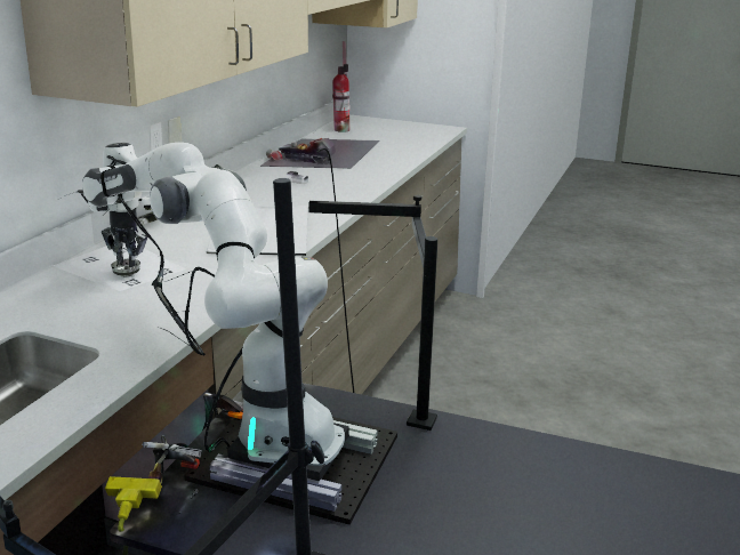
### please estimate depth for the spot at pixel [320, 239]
2.61 m.

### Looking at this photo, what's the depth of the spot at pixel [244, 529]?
1.62 m.

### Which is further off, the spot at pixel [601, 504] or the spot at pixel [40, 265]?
The spot at pixel [40, 265].

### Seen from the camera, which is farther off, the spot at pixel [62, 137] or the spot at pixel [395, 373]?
The spot at pixel [395, 373].

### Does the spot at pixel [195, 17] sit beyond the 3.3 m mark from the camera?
No.

